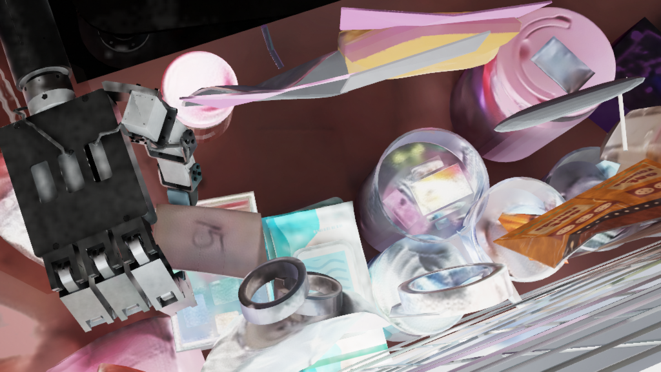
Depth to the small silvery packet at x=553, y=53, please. 1044 millimeters from the camera.
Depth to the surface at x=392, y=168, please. 1086 millimeters from the camera.
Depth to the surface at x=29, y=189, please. 851 millimeters from the camera.
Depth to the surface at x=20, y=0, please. 886 millimeters from the camera.
